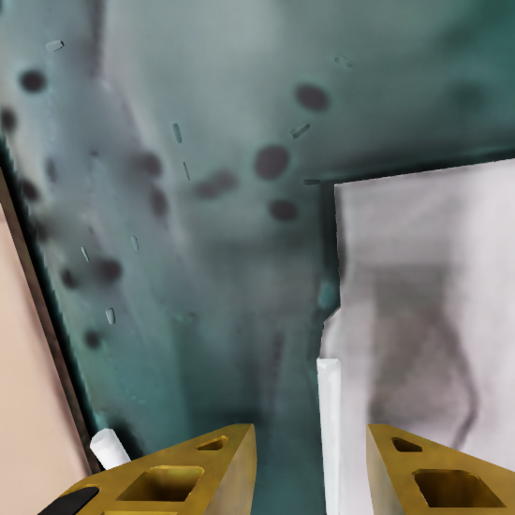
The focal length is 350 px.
- Which direction and how far sideways to align the fingertips with pixel (264, 53)? A rough figure will do. Say it as you would aloud.
- left: one centimetre
- For this frame, decide whether the end effector is aligned with pixel (288, 462) to within 0.7 centimetres. Reply YES or NO.
- NO
- How would the gripper need to translate, in its own coordinates, for its tips to touch pixel (269, 132)? A rough figure will do. Say it as you would aloud.
- left: one centimetre, up: seven centimetres and forward: one centimetre
- Looking at the wrist camera feed, what's the up/down separation between pixel (264, 53) and the gripper's pointing line? A rough figure will do. Say it as you would aloud.
- up: nine centimetres
- Please tell me the depth of pixel (264, 53) as seen from the camera. A rough figure will do. Say it as you would aloud.
- seven centimetres
- how much further does the gripper need to advance to be level with pixel (288, 462)
A rough figure will do. Say it as you would aloud.
- one centimetre
